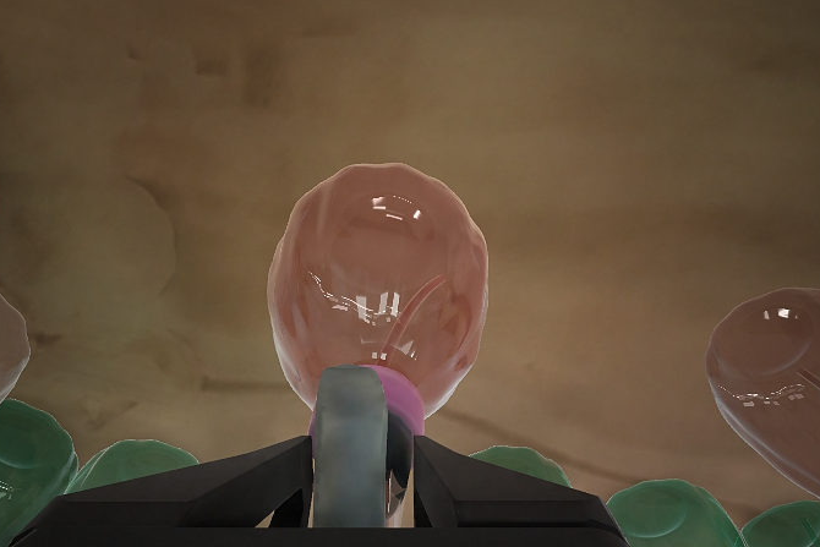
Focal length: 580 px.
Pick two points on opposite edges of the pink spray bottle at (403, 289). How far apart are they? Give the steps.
Real size ≈ 7.7 cm
Opposite edges: (268, 281), (488, 295)
Apparent size = sqrt((488 - 268)^2 + (295 - 281)^2) = 220 px
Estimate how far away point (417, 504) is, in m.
0.130
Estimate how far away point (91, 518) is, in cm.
6.6
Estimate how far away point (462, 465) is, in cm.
9.5
